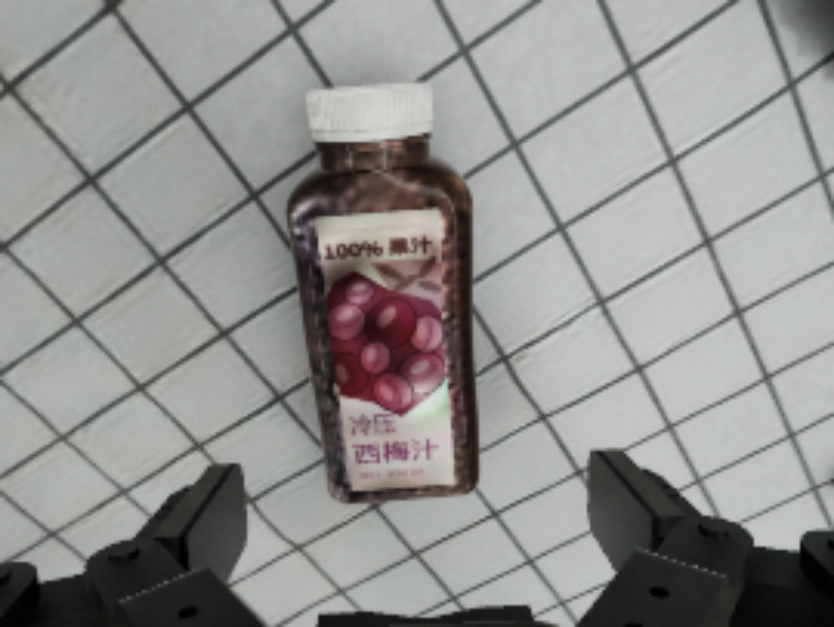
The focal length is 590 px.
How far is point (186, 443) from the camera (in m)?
0.28
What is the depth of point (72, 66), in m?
0.21
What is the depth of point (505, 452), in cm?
28.2
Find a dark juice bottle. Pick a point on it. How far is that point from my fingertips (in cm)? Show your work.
Where the fingertips would meet: pixel (416, 484), depth ~ 15.2 cm
Dark juice bottle: pixel (393, 239), depth ~ 19.6 cm
Ahead = object depth - fingertip depth = 19.6 - 15.2 = 4.4 cm
Right of the fingertips ~ -0.7 cm
Down from the fingertips ~ -6.9 cm
Total distance = sqrt(ahead**2 + right**2 + down**2) = sqrt(4.4**2 + (-0.7)**2 + (-6.9)**2) = 8.2 cm
